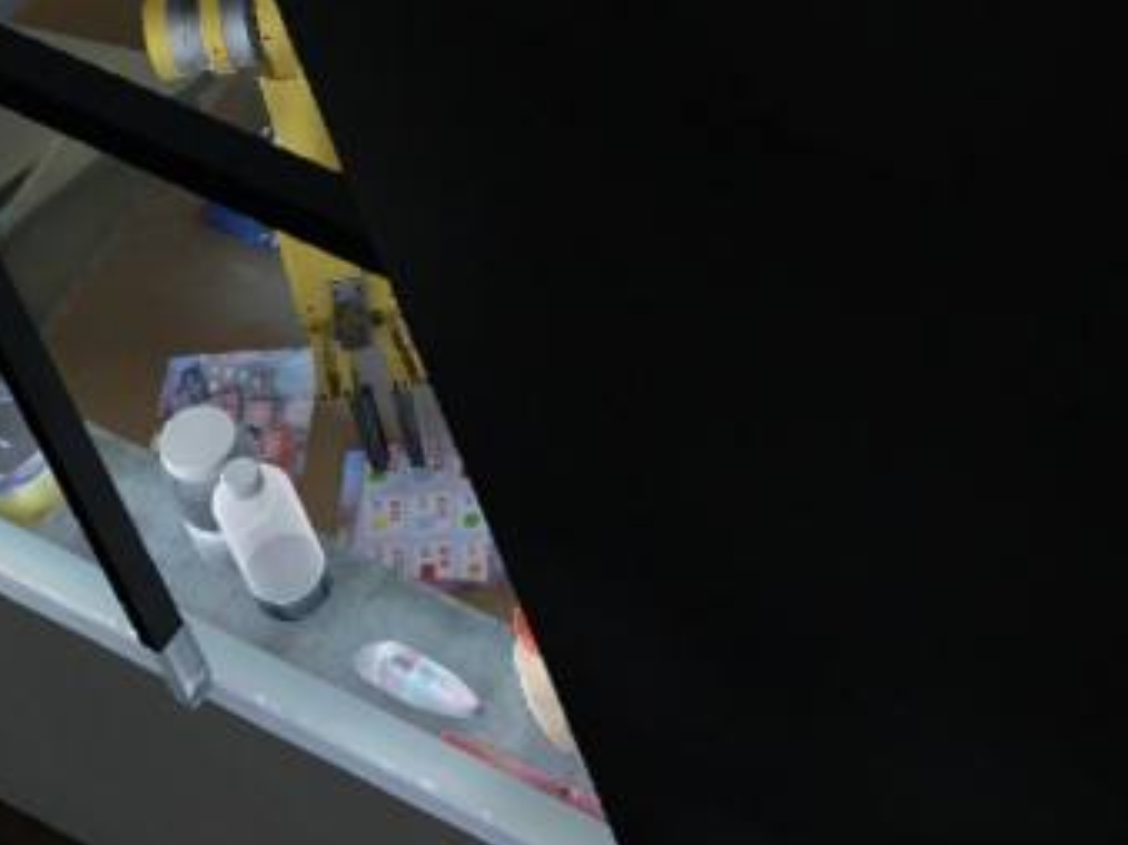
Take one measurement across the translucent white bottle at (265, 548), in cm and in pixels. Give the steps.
True size ~ 5.7 cm
Opposite edges: (237, 562), (310, 528)
Size in the image = sqrt((310 - 237)**2 + (562 - 528)**2) = 81 px
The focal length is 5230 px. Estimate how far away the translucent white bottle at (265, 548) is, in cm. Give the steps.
Distance from the camera = focal length * true size / size in the image = 5230 * 5.7 / 81 = 368.0 cm
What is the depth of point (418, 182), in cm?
256.4
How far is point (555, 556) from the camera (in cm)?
284.0
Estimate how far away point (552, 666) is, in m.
2.975
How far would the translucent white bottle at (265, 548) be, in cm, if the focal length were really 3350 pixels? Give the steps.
Distance from the camera = focal length * true size / size in the image = 3350 * 5.7 / 81 = 235.7 cm
